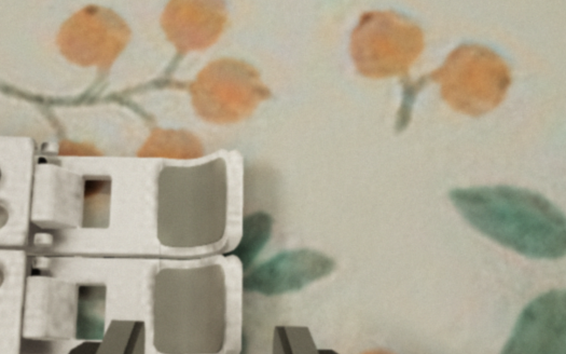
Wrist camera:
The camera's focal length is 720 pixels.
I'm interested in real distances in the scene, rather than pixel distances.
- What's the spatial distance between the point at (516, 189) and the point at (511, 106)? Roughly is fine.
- 1 inch
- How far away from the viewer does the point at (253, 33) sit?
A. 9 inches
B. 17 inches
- A.
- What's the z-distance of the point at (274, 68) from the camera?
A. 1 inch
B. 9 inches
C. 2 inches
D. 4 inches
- B.
